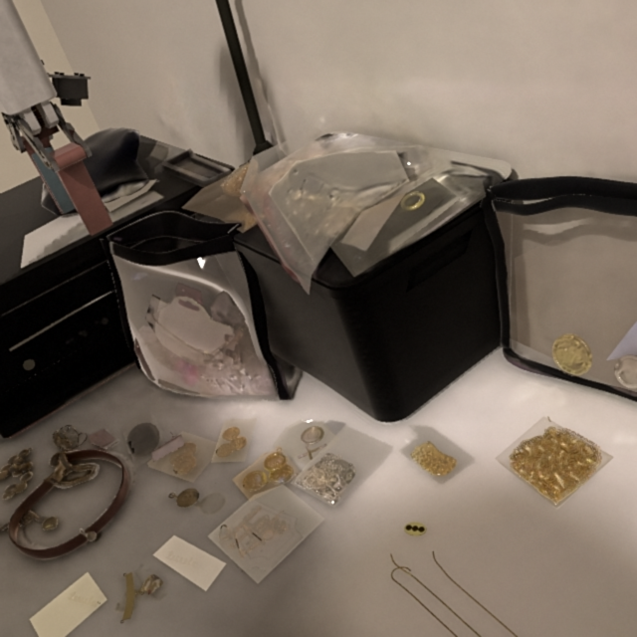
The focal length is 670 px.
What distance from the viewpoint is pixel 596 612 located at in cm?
41.3

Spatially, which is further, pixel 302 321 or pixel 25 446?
pixel 25 446

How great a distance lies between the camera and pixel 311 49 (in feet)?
2.381

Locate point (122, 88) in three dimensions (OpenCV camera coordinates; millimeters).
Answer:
(-382, -450, 1307)

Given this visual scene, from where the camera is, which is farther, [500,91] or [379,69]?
[379,69]

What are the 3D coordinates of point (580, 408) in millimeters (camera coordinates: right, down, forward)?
(216, 74, 551)

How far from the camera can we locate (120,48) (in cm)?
120.0

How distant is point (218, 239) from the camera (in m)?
0.610

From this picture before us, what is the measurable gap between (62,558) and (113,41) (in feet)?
3.168

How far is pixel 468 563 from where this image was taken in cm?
46.3

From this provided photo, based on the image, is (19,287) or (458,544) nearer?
(458,544)

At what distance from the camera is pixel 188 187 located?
0.775 m

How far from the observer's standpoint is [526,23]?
489 millimetres

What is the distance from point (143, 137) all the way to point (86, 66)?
55.0 cm

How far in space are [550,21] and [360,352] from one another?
10.99 inches

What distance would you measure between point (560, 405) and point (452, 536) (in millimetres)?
156

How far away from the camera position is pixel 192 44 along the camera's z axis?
0.956 metres
